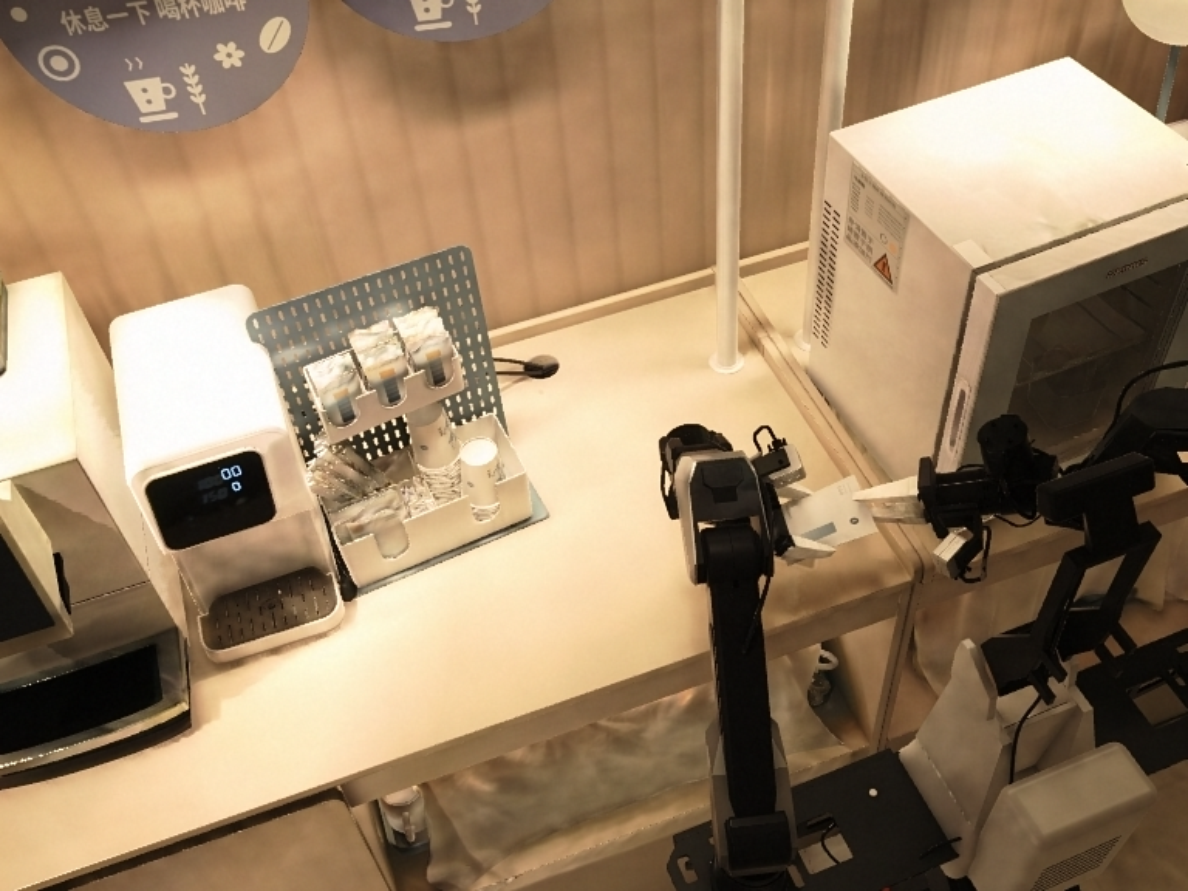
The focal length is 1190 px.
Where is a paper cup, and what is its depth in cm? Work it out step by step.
Location: (483, 460)
Edge pixels: (481, 438), (485, 521)
Size in pixels = √((485 - 481)² + (521 - 438)²) = 83 px
True size ≈ 12.4 cm
Depth = focal length · true size / size in pixels = 1190 · 12.4 / 83 = 177.8 cm
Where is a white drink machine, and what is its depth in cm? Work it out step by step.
Location: (197, 351)
Edge pixels: (160, 304), (259, 582)
Size in pixels = √((259 - 160)² + (582 - 304)²) = 295 px
True size ≈ 39.9 cm
Depth = focal length · true size / size in pixels = 1190 · 39.9 / 295 = 161.0 cm
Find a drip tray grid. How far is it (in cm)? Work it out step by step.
Location: (324, 582)
Edge pixels: (201, 630), (334, 586)
Size in pixels = √((334 - 201)² + (630 - 586)²) = 140 px
True size ≈ 18.6 cm
Depth = focal length · true size / size in pixels = 1190 · 18.6 / 140 = 158.1 cm
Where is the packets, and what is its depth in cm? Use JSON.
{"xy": [433, 368], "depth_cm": 151.4}
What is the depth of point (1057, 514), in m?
1.039
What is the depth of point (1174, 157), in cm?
145.7
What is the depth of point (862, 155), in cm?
150.5
